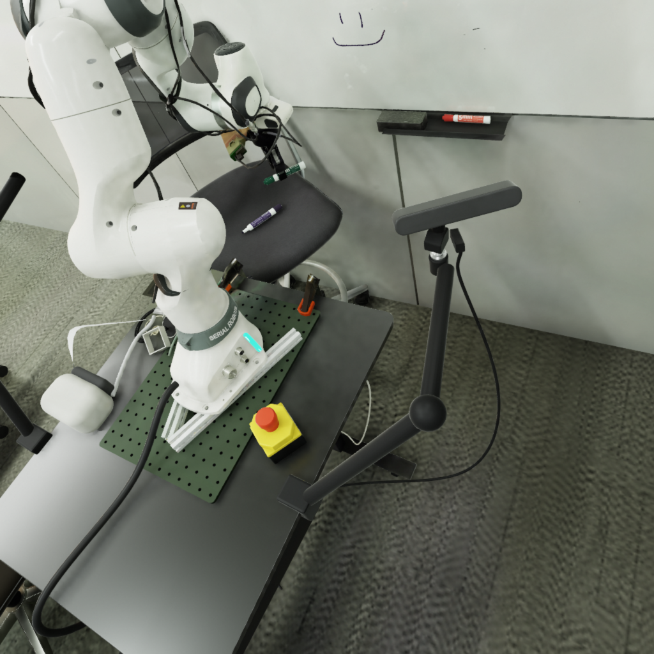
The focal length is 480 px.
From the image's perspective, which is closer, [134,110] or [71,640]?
[134,110]

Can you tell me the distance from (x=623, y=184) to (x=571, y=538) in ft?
3.327

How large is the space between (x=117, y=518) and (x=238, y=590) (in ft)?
0.941

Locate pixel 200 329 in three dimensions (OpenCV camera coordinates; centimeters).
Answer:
(-23.2, 0.5, 88.8)

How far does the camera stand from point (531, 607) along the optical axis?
54.06 inches

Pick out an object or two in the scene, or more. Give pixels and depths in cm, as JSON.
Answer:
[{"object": "eraser", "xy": [413, 122], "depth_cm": 124.5}, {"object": "white rounded box", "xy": [85, 400], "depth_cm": 99.1}, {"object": "emergency stop button", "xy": [285, 436], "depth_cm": 85.7}, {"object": "black marker tray", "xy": [474, 132], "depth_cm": 121.5}]

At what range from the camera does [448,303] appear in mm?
706

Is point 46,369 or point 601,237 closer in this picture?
point 601,237

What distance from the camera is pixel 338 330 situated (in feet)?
3.412

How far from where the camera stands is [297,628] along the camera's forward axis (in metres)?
1.482

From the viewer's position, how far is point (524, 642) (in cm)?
133.2

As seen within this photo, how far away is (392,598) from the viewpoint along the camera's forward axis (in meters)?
1.466

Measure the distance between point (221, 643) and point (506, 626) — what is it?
970 mm

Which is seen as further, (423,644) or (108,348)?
(108,348)

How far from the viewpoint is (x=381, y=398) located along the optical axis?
184.8cm

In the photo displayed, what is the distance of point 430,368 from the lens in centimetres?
64.3

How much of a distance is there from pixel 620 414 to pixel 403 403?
0.719m

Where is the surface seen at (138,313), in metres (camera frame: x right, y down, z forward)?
(-0.944, -0.069, 2.427)
